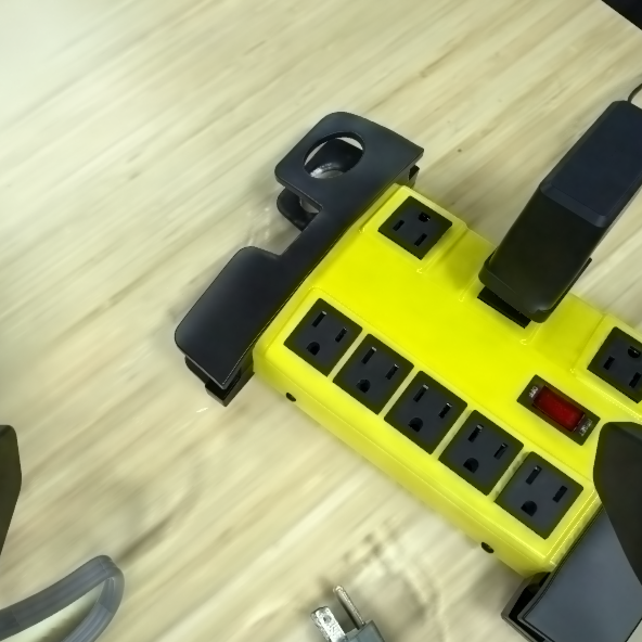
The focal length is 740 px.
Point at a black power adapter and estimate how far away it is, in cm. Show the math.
Location: (568, 227)
Edges: (541, 181), (610, 229)
Size in pixels = sqrt((610 - 541)^2 + (229 - 181)^2) = 84 px
True size ≈ 3.2 cm
Depth = focal length * true size / size in pixels = 740 * 3.2 / 84 = 28.2 cm
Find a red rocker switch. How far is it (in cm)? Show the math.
Location: (559, 413)
Edges: (538, 395), (578, 422)
Size in pixels = sqrt((578 - 538)^2 + (422 - 395)^2) = 48 px
True size ≈ 2.0 cm
Depth = focal length * true size / size in pixels = 740 * 2.0 / 48 = 30.8 cm
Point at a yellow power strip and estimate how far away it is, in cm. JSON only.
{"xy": [450, 348], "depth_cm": 33.2}
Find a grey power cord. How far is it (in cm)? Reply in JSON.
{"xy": [100, 616], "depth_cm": 32.1}
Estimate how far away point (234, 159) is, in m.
0.42
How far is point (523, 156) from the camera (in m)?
0.42
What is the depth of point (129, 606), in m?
0.34
